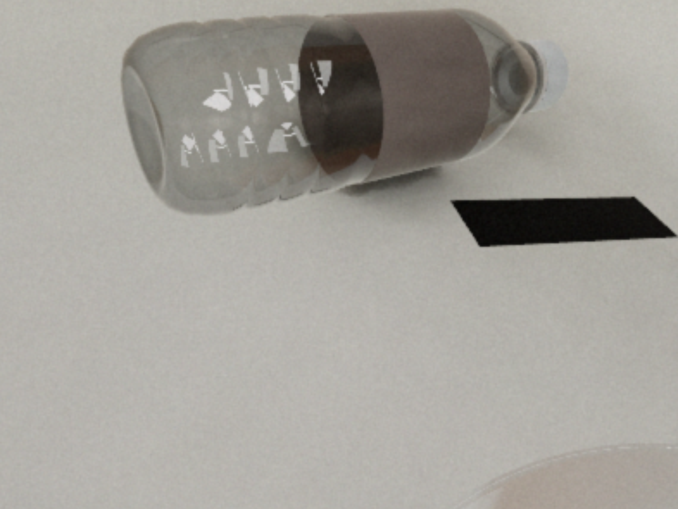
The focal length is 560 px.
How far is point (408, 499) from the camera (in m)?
0.121
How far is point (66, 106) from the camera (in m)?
0.230
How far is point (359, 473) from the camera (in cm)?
12.4
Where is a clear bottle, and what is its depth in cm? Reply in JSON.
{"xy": [409, 87], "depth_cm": 17.7}
